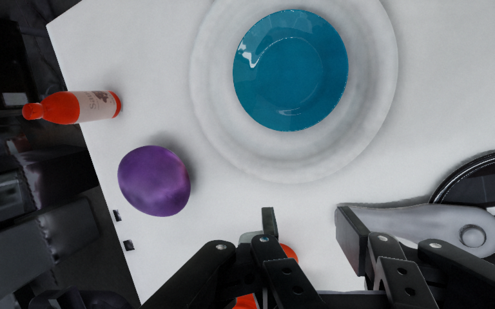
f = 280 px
Relative to my fingertips, how far to the side is the red sauce bottle @ column 53, row 104?
A. left: 21 cm
B. right: 21 cm
Answer:
A.
how far is the hand from pixel column 425, row 174 at the finger tips
A. 12 cm
B. 30 cm
C. 19 cm
D. 47 cm
Answer:
A.
Ignoring left-right and up-down, how far ahead of the fingers along the gripper's axis is the purple fruit @ column 165, row 190?
A. 9 cm
B. 6 cm
Answer:
A.
To grab pixel column 385, row 121, do I steer left or right?
A. left
B. right
Answer:
B.
how far sideways is the purple fruit @ column 165, row 190 from the tool tip
A. right: 11 cm
B. left: 11 cm
Answer:
B.
